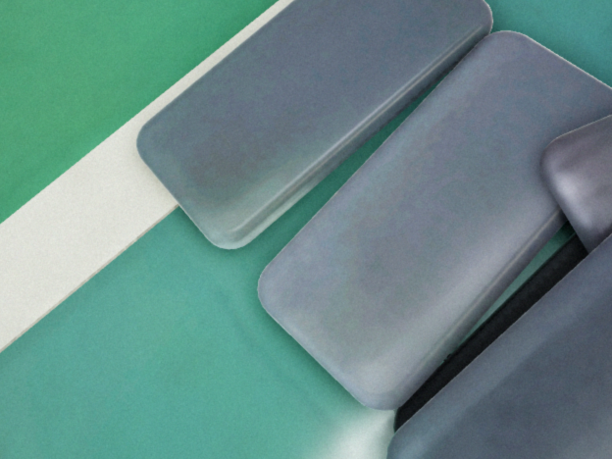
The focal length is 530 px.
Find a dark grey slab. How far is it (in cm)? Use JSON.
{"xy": [412, 270], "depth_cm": 15.0}
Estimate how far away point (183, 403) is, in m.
0.16
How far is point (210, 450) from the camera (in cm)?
15.2
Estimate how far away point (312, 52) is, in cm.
17.3
